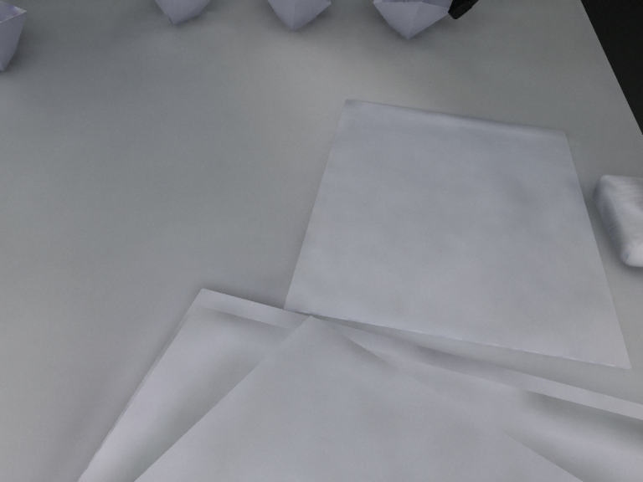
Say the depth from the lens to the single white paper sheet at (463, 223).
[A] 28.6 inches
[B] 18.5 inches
B
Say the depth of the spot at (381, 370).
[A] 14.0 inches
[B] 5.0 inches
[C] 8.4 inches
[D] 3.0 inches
A
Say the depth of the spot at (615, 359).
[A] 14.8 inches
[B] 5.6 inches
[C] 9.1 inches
A
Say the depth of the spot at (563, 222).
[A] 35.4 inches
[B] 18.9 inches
B
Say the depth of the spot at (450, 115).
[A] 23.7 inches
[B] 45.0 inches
A
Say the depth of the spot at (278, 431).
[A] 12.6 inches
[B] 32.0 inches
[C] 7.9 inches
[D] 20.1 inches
A
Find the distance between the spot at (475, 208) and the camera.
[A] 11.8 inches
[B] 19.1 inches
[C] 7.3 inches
B
